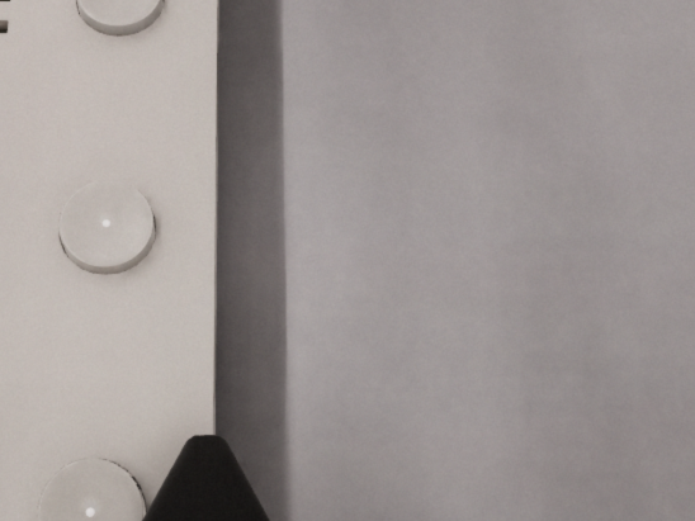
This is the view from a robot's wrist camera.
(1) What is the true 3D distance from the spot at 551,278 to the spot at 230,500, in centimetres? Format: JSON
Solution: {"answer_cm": 10.0}
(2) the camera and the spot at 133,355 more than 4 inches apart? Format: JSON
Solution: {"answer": true}
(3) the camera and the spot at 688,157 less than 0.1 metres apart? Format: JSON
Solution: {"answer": false}
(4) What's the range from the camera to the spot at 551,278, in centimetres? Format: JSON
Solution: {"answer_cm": 17.4}
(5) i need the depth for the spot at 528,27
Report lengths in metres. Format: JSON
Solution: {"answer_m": 0.194}
